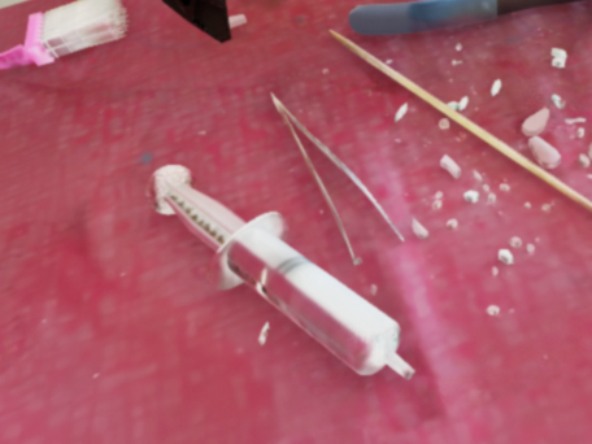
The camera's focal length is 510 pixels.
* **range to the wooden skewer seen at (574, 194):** 194 millimetres
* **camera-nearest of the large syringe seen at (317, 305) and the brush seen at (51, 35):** the large syringe
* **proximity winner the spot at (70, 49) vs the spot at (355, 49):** the spot at (355, 49)
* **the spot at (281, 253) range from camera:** 202 millimetres
